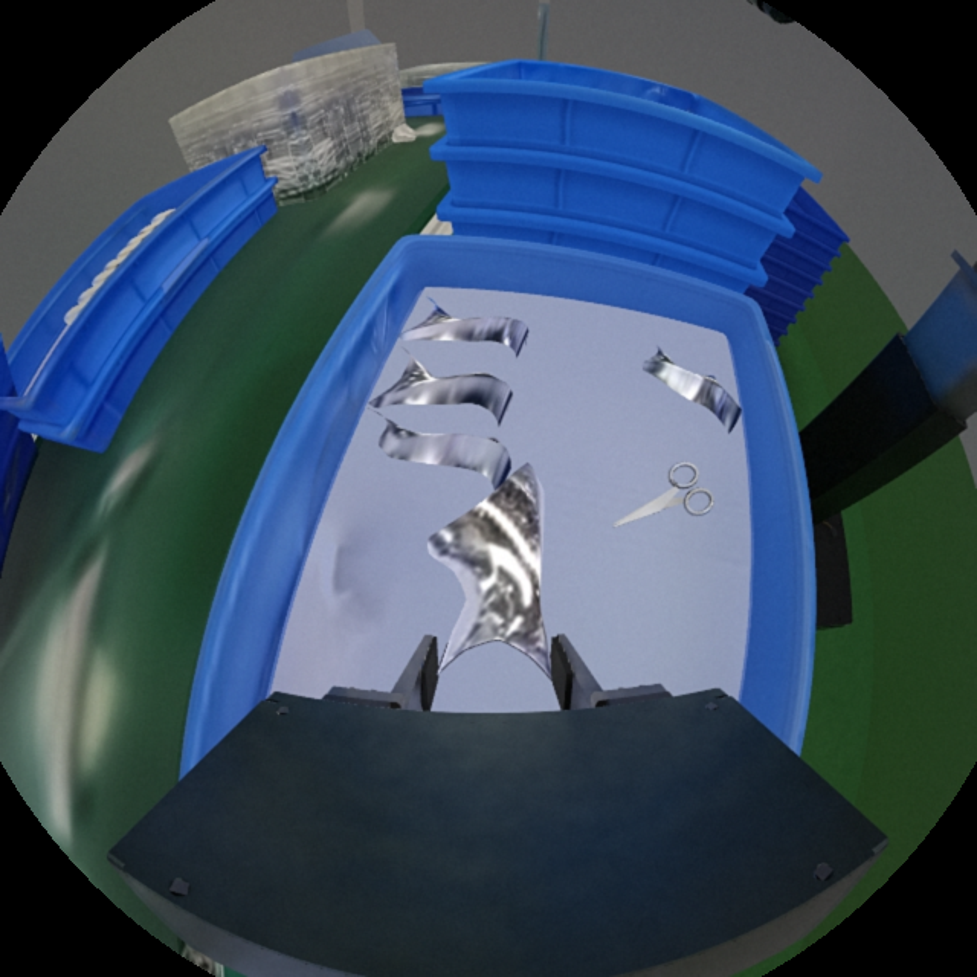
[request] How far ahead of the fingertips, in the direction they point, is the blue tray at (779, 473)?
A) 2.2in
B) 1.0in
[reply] A
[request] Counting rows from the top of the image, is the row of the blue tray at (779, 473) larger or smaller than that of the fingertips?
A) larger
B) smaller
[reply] B
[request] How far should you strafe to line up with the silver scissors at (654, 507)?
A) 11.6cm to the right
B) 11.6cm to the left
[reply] A
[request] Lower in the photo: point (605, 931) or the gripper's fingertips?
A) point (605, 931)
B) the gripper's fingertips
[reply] A
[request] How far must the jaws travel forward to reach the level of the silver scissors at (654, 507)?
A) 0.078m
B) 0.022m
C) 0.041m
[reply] A
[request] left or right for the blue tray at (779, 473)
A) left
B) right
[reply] B
